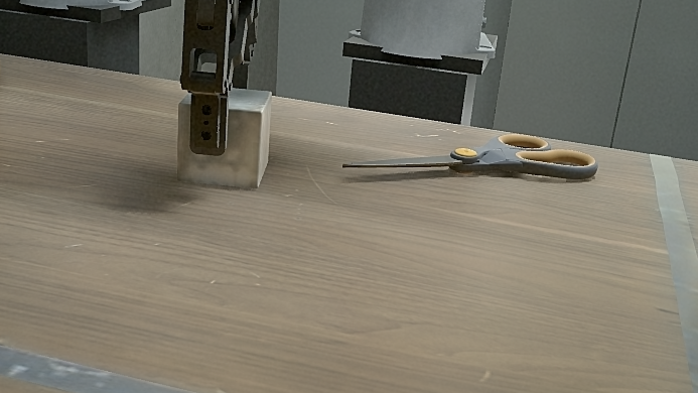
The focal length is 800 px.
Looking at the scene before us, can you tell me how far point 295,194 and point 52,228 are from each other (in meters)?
0.153

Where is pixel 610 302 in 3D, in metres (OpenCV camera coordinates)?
(0.136, 0.055, 0.419)

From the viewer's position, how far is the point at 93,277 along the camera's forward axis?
0.396 metres

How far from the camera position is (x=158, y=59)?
2.443m

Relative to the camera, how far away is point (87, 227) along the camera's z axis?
0.450 meters

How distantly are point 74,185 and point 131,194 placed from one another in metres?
0.039

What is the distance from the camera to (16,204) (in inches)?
18.54

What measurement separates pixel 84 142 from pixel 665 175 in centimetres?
44.5

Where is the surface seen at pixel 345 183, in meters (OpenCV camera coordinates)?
(-0.002, -0.009, 0.551)

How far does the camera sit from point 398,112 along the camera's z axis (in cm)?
97.3

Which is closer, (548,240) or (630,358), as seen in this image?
(630,358)

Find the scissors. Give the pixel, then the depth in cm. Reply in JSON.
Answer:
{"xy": [535, 160], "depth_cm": 61.5}

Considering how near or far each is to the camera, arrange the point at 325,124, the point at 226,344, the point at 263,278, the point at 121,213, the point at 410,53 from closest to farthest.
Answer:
the point at 226,344, the point at 263,278, the point at 121,213, the point at 325,124, the point at 410,53

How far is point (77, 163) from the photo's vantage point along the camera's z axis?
542mm

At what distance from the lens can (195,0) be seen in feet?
1.457

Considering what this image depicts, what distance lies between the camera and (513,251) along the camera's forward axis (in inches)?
18.48

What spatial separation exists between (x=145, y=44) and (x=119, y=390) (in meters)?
2.165

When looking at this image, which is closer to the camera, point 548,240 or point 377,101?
point 548,240
